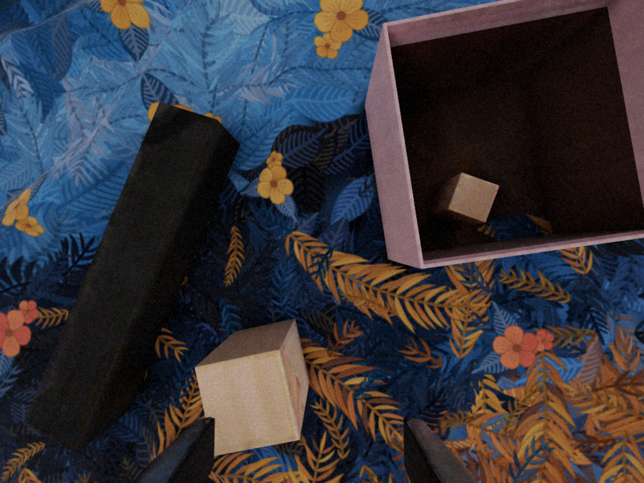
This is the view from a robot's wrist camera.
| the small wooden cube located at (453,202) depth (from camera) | 15.9 cm |
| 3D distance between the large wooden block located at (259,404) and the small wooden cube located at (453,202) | 19.7 cm |
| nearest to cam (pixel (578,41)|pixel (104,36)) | Pixel (578,41) |
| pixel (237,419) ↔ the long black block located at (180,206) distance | 15.4 cm |
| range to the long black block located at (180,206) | 16.0 cm |
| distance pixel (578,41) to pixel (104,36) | 39.2 cm |
